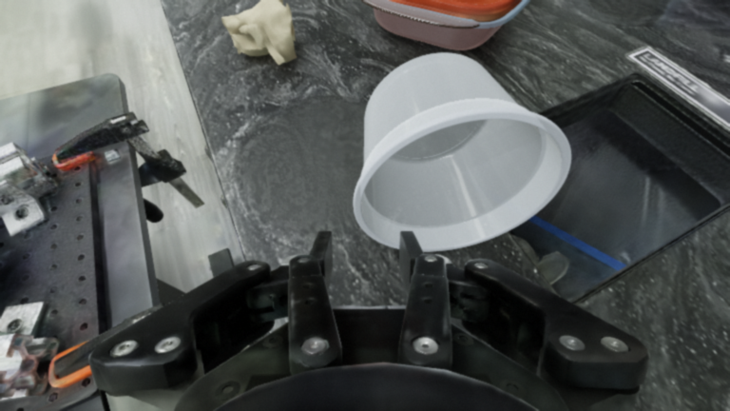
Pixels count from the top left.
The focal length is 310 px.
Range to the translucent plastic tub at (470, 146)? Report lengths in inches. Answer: It's about 9 inches away.
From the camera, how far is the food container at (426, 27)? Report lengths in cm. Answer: That's 31 centimetres.
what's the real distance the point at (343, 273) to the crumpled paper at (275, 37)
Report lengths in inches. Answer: I get 9 inches.
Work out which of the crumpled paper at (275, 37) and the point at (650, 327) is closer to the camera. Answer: I'd say the point at (650, 327).
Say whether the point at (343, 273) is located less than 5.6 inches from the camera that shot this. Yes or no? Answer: No.
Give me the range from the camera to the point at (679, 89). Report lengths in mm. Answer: 305 millimetres from the camera.
